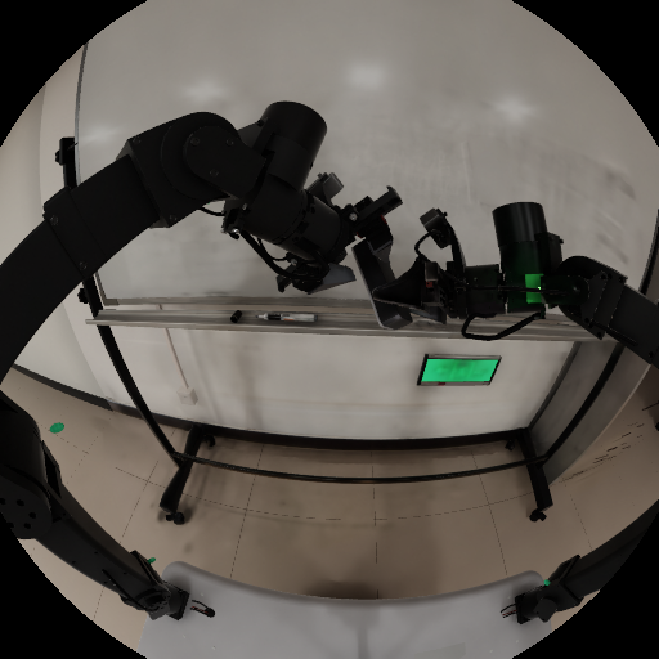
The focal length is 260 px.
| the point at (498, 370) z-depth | 1008 mm |
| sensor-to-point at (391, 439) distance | 1251 mm |
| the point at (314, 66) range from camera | 292 mm |
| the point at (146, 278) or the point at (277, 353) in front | the point at (146, 278) |
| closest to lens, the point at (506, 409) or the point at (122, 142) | the point at (122, 142) |
